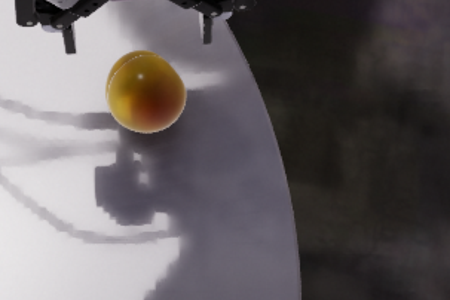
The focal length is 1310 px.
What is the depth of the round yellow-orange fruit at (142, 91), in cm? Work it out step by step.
True size ≈ 6.0 cm
Endpoints: (114, 63), (173, 122)
Size in pixels = √((173 - 114)² + (122 - 63)²) = 83 px
Distance from the camera = focal length × true size / size in pixels = 1310 × 6.0 / 83 = 94.7 cm
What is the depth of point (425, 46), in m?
1.853
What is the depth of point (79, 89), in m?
0.985
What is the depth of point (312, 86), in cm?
182.5
